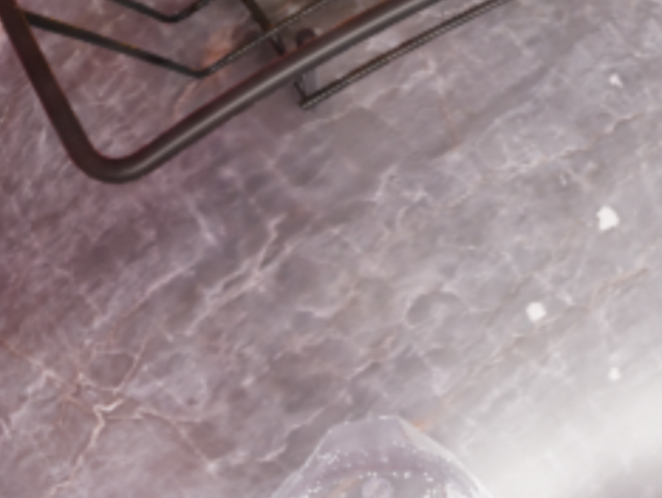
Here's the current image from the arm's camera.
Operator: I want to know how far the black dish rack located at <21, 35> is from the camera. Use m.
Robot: 0.112 m
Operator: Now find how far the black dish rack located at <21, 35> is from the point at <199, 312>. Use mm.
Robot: 140 mm
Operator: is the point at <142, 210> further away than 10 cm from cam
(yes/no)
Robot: yes
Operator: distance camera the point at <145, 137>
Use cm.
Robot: 23.5 cm
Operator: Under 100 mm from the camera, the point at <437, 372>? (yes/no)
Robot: no
